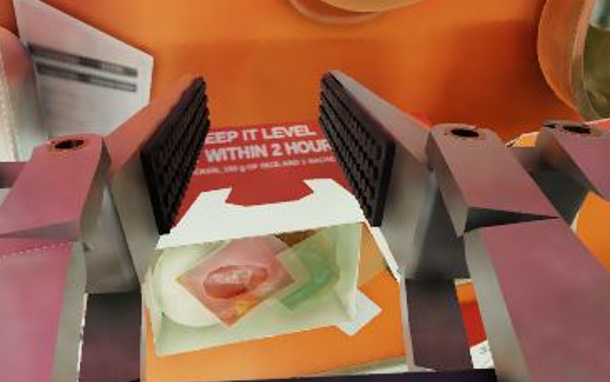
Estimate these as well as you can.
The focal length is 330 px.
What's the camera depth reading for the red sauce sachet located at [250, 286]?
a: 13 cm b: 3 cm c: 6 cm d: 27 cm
d
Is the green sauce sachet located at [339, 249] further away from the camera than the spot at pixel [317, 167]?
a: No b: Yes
b
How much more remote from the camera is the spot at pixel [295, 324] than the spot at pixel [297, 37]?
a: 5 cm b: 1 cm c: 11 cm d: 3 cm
a
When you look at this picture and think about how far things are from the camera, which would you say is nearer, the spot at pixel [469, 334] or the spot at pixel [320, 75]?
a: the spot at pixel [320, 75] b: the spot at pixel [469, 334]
a
